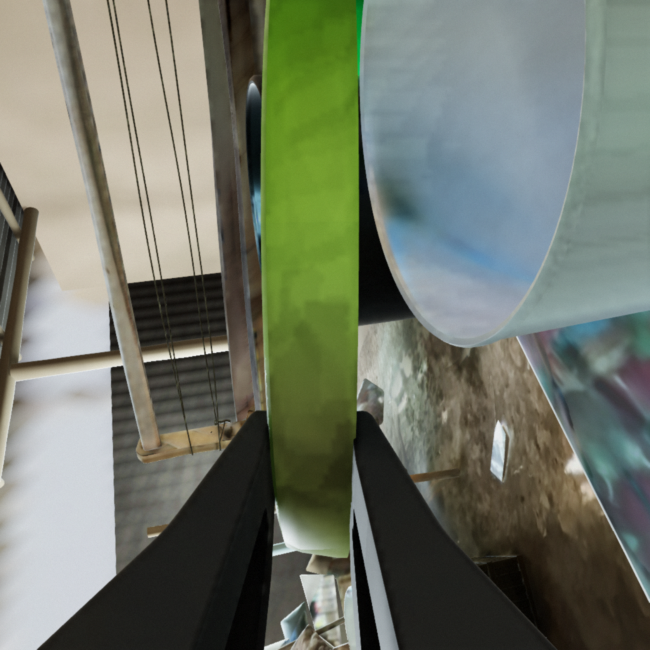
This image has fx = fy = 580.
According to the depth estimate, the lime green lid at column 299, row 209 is seventy-five millimetres from the camera.
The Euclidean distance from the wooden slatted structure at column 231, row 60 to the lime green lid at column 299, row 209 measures four hundred sixty-nine millimetres.
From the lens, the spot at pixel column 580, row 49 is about two hundred twenty-five millimetres away.
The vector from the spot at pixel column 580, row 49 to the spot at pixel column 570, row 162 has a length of forty-two millimetres.
